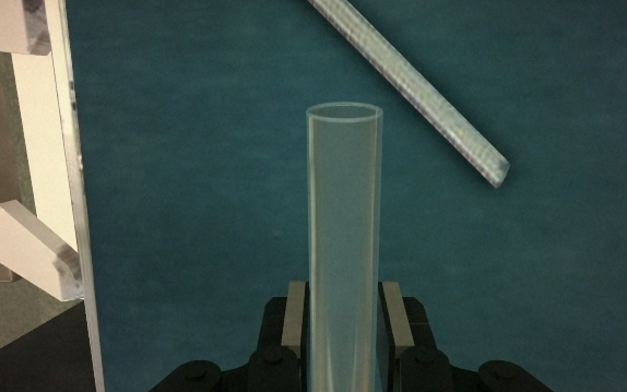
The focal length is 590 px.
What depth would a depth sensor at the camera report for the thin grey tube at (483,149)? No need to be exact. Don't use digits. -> Thirty centimetres
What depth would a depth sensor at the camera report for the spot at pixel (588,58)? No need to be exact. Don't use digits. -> Twenty-nine centimetres
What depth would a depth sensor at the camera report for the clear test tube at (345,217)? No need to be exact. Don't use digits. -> Sixteen centimetres
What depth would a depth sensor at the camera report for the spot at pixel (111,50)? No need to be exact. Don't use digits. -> Thirty-five centimetres
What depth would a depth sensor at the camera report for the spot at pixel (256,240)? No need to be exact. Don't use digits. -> Thirty-six centimetres
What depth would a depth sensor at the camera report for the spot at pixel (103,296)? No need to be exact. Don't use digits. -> Thirty-nine centimetres
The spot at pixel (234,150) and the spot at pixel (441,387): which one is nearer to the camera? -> The spot at pixel (441,387)
